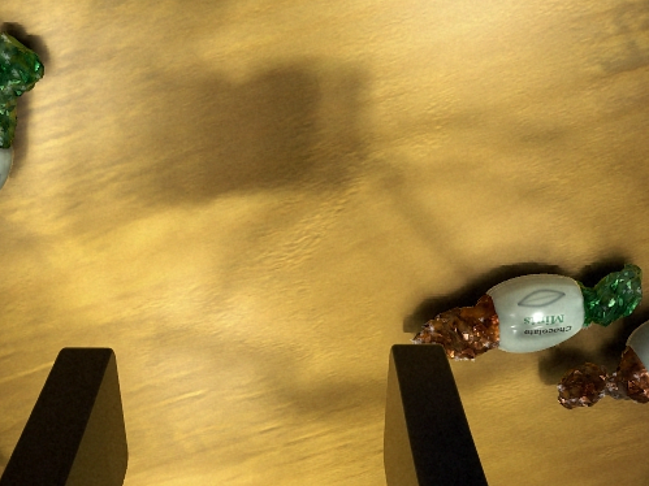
Input: How far away from the viewer does the surface at (648, 432) sit?
1. 231 mm
2. 106 mm
Output: 1. 231 mm
Input: Let me know the depth of the surface at (377, 347).
1. 212 mm
2. 99 mm
Output: 1. 212 mm
Input: So how far away from us is the surface at (60, 34) in this picture?
1. 57 mm
2. 98 mm
3. 169 mm
4. 33 mm
Output: 3. 169 mm
Input: Of the two, the surface at (156, 120) and the surface at (373, 403), which is closest to the camera?
1. the surface at (373, 403)
2. the surface at (156, 120)
Output: 2. the surface at (156, 120)
Input: How far from the surface at (373, 403) is the surface at (648, 432)?
1. 83 mm
2. 49 mm
Output: 1. 83 mm
Input: Can you tell how far the surface at (34, 89) is from the camera?
1. 174 mm
2. 329 mm
3. 92 mm
Output: 1. 174 mm
Input: What distance is the surface at (307, 226) from the camera at?
1. 194 mm
2. 115 mm
Output: 1. 194 mm
